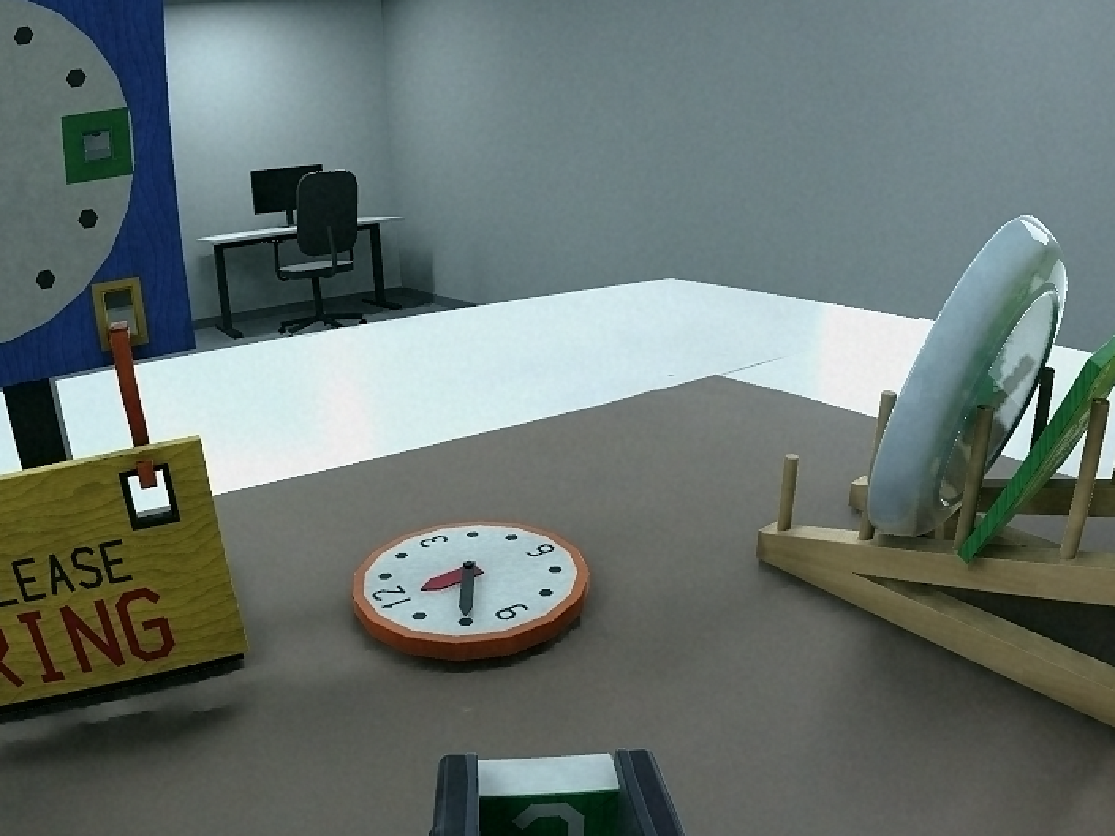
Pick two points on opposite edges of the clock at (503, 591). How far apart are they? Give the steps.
Physical size ≈ 12.5 cm
Endpoints: (353, 591), (587, 591)
Apparent size = 587 − 353 = 234 px
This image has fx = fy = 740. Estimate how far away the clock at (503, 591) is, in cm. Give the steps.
Distance = focal length × physical size / apparent size = 740 × 12.5 / 234 = 39.5 cm
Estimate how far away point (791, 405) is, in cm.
67.3
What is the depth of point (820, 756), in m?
0.252
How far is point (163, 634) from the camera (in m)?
0.290
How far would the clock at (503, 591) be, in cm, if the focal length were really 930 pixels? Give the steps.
Distance = focal length × physical size / apparent size = 930 × 12.5 / 234 = 49.7 cm
